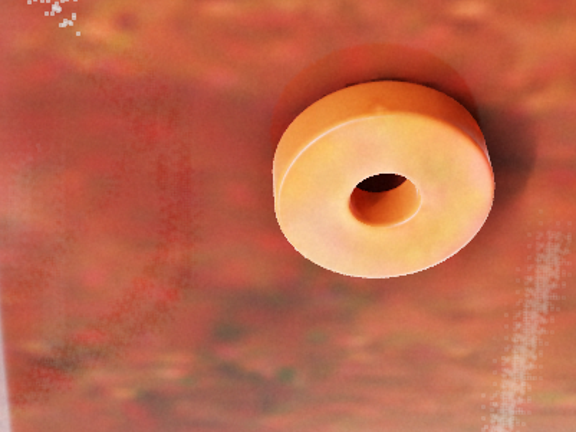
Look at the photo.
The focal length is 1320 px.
**Guess how far the orange hanoi block near (345, 231) is from the lens.**
Approximately 0.188 meters

**For this image, determine the depth of the surface at (71, 32).**
Approximately 0.173 meters

**Estimate the distance from the camera to the surface at (477, 375).**
Approximately 0.223 meters

